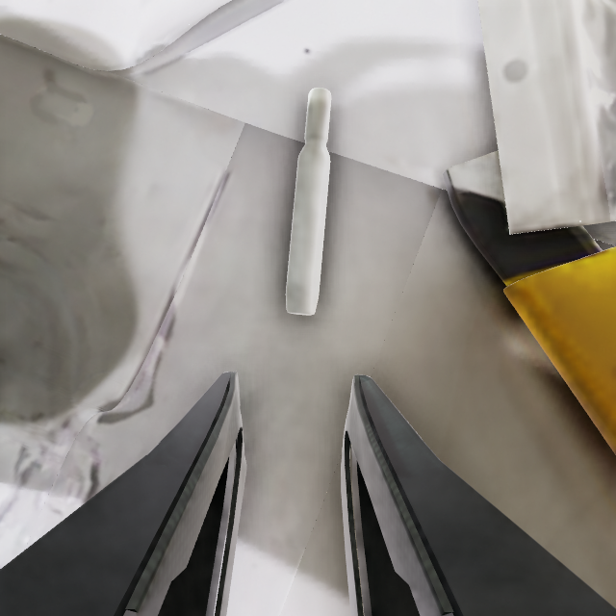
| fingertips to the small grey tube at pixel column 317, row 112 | 7.3 centimeters |
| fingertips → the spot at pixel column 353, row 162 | 6.8 centimeters |
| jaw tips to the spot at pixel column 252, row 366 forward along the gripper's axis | 1.8 centimeters |
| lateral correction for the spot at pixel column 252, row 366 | left |
